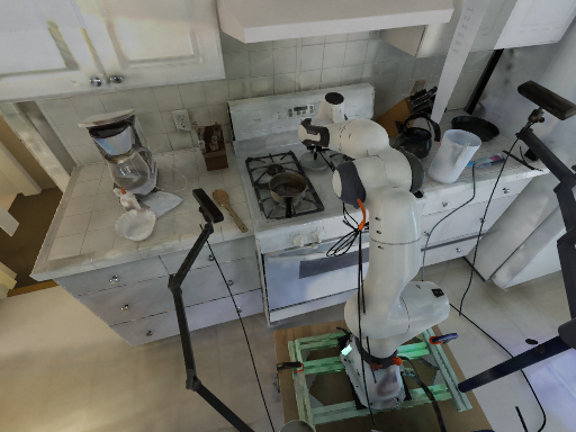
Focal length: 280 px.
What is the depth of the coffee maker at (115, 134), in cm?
104.6
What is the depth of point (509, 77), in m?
1.48
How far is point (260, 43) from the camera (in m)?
1.20
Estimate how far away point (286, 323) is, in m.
1.74
